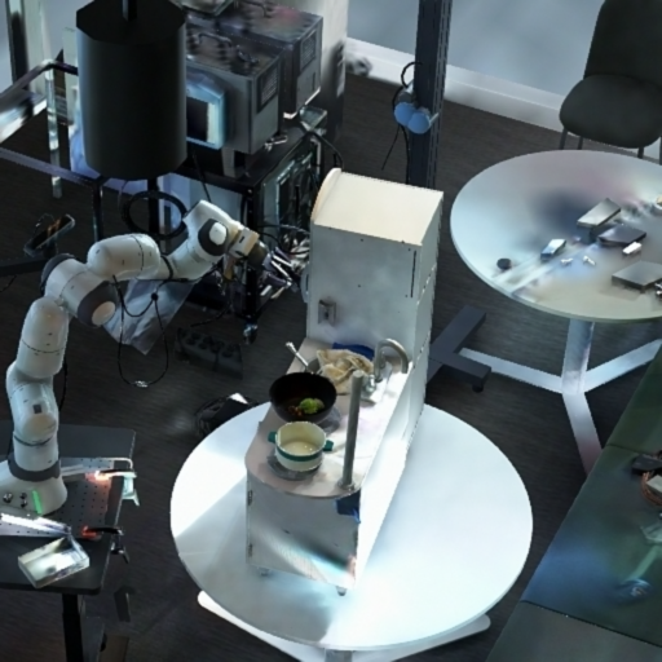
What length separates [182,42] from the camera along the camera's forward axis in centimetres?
272.7

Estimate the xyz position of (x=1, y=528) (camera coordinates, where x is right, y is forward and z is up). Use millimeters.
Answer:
(-850, 4448, -509)

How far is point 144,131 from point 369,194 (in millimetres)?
1809

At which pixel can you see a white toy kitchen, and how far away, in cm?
[353,252], 442.1 cm

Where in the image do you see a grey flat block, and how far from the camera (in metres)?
(605,235), 5.815 metres

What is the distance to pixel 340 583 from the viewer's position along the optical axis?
4.448 m

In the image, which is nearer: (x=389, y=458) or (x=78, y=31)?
(x=78, y=31)

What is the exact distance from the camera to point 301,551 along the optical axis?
441.8 cm

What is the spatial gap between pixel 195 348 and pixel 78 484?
1.849m

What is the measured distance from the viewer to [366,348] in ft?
15.062

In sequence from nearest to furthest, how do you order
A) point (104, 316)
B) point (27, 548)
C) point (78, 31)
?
point (78, 31), point (104, 316), point (27, 548)

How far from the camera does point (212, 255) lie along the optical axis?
4377 millimetres

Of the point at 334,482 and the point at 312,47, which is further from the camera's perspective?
the point at 312,47

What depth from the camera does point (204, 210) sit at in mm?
4434

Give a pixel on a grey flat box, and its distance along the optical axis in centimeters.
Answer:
[629,277], 563.1 centimeters

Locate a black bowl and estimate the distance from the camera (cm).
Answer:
(305, 387), 440.0 cm

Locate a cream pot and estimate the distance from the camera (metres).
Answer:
[305, 453], 4.240 metres

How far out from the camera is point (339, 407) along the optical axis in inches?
174.07

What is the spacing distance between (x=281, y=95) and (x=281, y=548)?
2.157 meters

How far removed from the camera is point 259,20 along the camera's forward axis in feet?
20.173

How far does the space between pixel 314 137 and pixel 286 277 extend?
80.05 inches

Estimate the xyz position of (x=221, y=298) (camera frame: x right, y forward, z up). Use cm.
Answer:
(-40.7, 641.1, 12.3)

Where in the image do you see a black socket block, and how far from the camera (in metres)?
(203, 347), 6.396 metres
